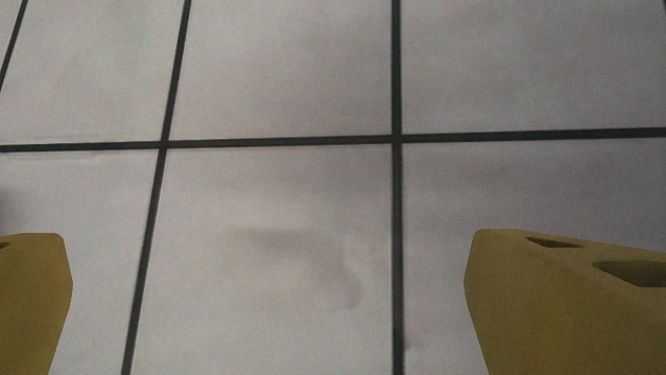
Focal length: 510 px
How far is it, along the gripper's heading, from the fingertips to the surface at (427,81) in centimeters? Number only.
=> 12.5
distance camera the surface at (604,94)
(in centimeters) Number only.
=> 18.7
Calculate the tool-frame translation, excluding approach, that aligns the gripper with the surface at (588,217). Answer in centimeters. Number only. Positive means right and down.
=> [+10.9, +4.0]
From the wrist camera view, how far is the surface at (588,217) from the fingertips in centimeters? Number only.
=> 13.7
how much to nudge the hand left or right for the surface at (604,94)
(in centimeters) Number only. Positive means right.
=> +12.3
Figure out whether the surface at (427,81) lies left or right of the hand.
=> right
